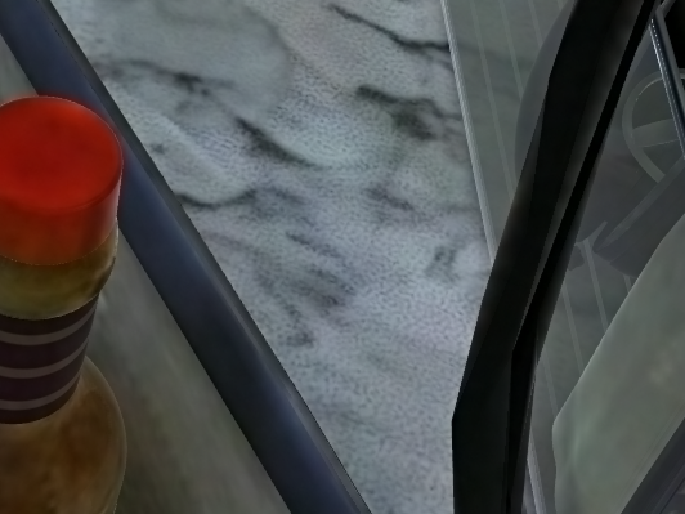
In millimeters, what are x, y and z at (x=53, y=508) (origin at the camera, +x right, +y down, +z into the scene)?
(-51, 44, 332)

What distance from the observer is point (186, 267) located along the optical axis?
1.181 ft

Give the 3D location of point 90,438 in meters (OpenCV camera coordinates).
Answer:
(-0.045, 0.033, 0.337)

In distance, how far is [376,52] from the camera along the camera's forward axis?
1.851ft

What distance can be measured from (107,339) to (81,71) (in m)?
0.061

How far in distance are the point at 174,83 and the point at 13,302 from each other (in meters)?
0.255

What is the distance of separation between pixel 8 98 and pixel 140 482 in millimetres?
90

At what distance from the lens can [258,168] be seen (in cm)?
52.6

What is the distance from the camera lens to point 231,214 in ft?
1.688

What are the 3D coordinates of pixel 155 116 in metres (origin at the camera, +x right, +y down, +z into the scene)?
(-0.053, -0.040, 0.529)

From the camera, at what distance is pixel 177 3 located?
0.557 m

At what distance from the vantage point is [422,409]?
491 millimetres

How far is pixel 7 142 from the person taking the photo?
0.281 metres

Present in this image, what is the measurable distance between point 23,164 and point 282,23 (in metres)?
0.290

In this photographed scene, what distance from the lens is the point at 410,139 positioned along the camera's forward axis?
1.792ft

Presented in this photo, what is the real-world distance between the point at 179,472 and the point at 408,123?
0.185 meters

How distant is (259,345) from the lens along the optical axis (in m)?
0.344
